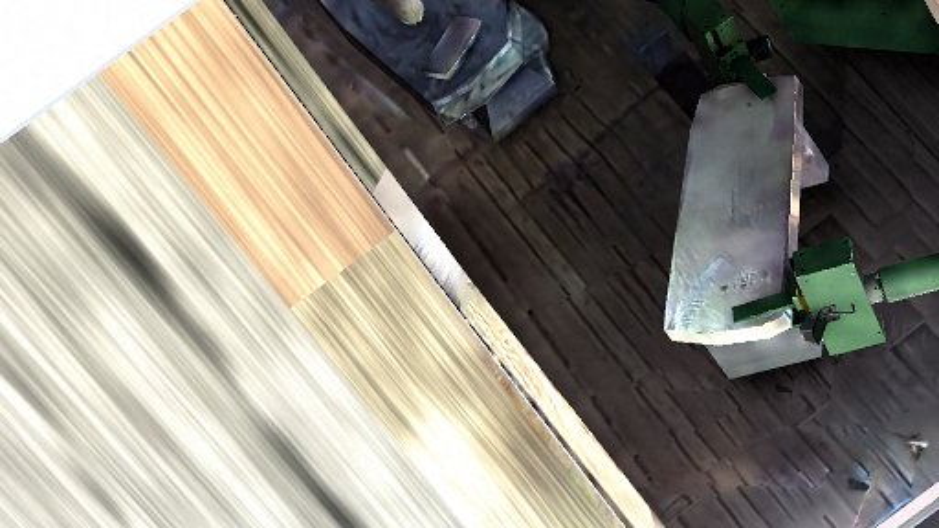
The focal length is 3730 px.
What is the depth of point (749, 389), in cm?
463.3
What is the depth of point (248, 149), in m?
3.696
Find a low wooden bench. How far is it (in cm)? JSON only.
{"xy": [762, 145], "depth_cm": 465.1}
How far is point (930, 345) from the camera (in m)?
4.541
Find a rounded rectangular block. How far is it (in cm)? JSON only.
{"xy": [444, 68], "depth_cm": 509.3}
